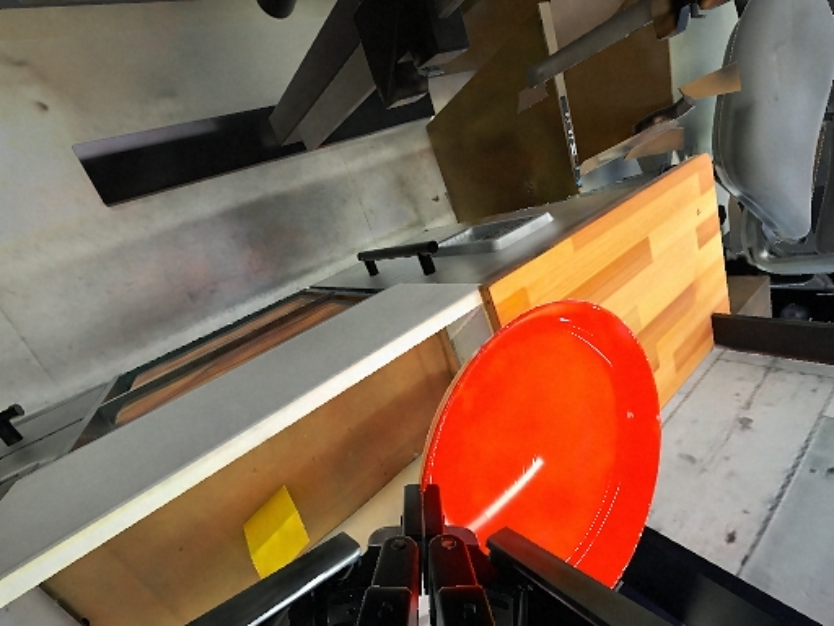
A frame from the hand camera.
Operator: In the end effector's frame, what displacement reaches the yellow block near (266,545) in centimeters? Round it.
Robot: It's 11 centimeters to the left, 8 centimeters down and 9 centimeters forward.
